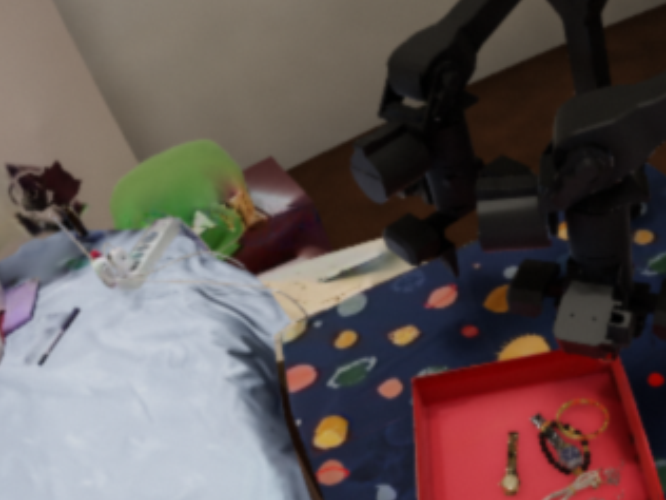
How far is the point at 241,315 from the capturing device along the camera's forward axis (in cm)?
99.7

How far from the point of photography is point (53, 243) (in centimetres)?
140.8

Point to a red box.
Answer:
[473,458]

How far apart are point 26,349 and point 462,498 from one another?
84.3cm

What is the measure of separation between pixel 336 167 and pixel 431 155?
5.759 feet

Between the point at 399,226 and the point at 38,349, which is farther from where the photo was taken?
the point at 38,349

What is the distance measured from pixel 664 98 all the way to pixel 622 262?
158 millimetres

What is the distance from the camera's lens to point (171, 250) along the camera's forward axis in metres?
1.21

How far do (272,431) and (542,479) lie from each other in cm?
33.6

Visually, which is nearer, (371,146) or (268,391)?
(371,146)

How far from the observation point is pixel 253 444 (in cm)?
74.8

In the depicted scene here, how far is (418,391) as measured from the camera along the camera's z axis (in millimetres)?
729

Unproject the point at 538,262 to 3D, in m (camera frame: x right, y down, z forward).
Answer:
(0.203, 0.011, 0.616)

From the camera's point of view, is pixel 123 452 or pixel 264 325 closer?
pixel 123 452

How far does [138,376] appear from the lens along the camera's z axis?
2.965 feet

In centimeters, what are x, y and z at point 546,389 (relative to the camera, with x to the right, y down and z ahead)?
(24.7, 15.7, 70.1)

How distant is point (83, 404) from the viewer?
2.941ft

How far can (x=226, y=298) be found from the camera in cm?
106.0
